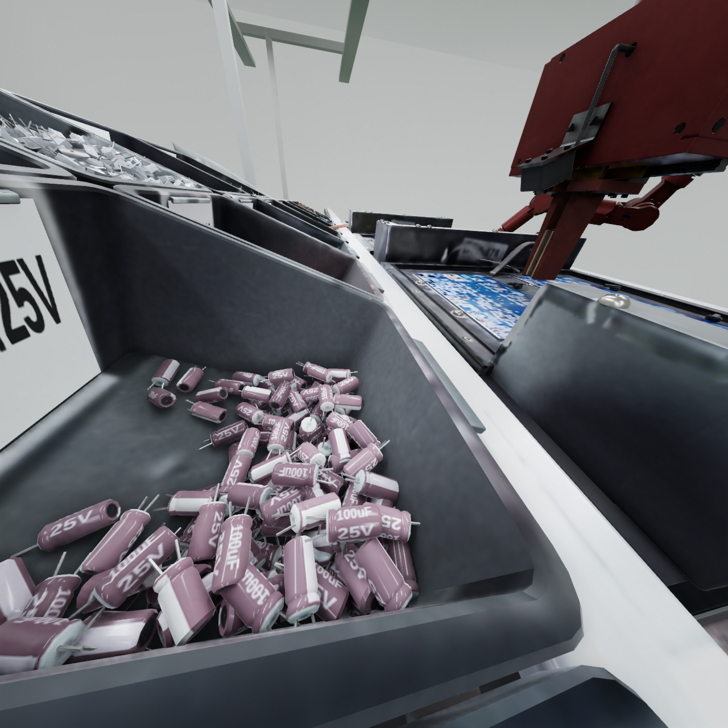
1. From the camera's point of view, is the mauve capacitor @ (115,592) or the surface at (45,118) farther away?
the surface at (45,118)
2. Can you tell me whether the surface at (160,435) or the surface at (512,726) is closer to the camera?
the surface at (512,726)
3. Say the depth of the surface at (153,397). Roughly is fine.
8 cm
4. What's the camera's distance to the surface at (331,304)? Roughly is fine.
11 cm
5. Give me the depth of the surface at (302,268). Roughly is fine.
10 cm
